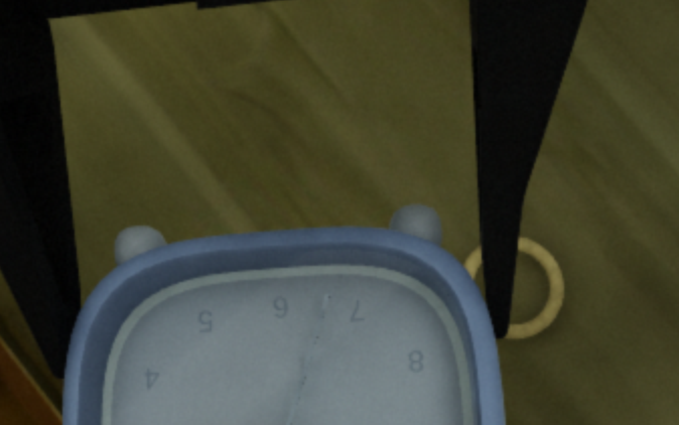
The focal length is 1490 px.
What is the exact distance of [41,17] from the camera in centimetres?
32.0

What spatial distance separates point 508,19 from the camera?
10.67 inches

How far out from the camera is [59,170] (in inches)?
12.88

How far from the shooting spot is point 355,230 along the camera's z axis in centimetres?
30.9

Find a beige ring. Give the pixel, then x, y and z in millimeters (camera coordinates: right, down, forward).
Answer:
(553,278), at (82, 25, 570)

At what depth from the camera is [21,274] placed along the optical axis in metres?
0.30

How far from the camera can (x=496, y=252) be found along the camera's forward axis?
0.30 metres

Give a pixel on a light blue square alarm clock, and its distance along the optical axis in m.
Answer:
(218, 399), 0.303 m

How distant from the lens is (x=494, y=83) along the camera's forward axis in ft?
0.91

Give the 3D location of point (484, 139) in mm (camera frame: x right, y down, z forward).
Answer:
(28, -14, 283)

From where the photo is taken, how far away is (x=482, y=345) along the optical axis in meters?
0.30
